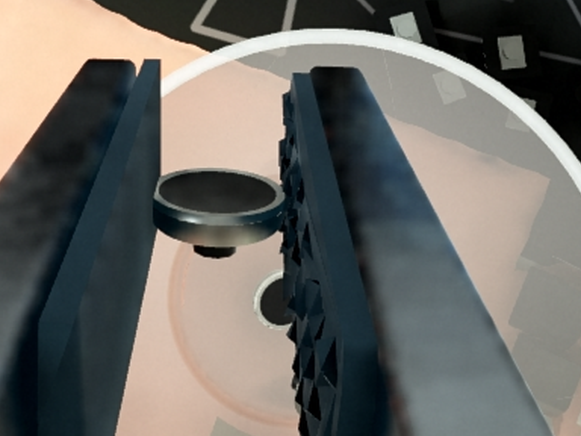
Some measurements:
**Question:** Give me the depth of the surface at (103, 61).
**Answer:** Approximately 3.5 inches.

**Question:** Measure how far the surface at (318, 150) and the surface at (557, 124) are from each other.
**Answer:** Approximately 7.0 inches.

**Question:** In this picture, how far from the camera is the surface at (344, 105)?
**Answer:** Approximately 3.1 inches.

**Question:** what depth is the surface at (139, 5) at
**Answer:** Approximately 8.9 inches.

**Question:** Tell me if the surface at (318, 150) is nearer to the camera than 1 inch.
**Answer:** Nope.

